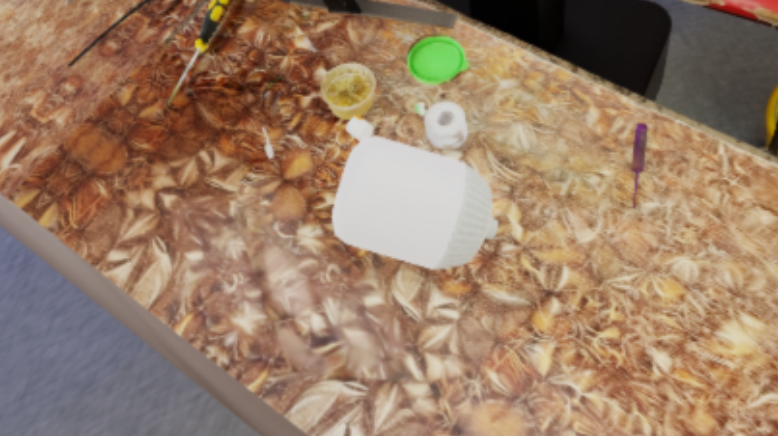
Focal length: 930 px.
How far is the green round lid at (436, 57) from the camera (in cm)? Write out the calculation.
Physical span ~ 7.6 cm
Edge pixels: (409, 72), (460, 46)
Span in the image = sqrt((460 - 409)**2 + (72 - 46)**2) = 57 px
Depth = focal length * physical span / span in the image = 930 * 7.6 / 57 = 124.0 cm
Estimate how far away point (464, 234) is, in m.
0.99
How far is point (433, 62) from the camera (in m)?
1.23
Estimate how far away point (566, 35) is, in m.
2.11
